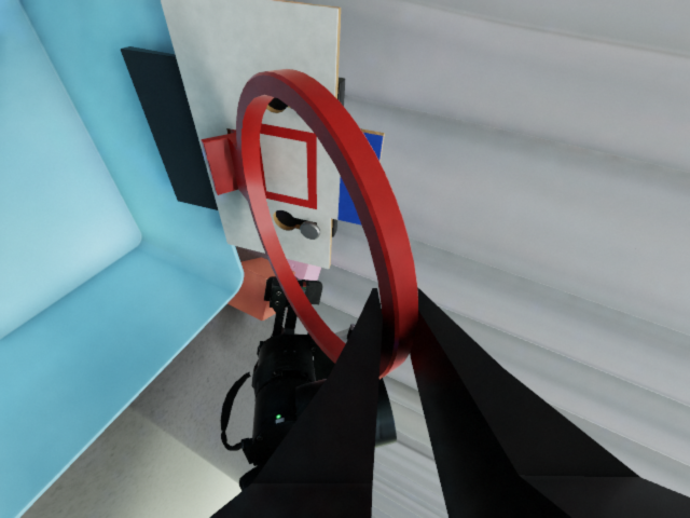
Query: Need depth of the hoop near 233,154 from the camera. In cm, please.
Result: Around 14.7 cm
Query: Estimate how far from the lens point 588,140 is. In cm, please.
Result: Around 30.6 cm
Query: Depth estimate for point 408,81, please. In cm, please.
Result: Around 34.4 cm
Query: Okay, point 459,146 versus point 559,71: which one's closer to the camera?
Result: Point 559,71
Query: what is distance of point 598,37 to the camera
In cm, please.
Result: Around 27.0 cm
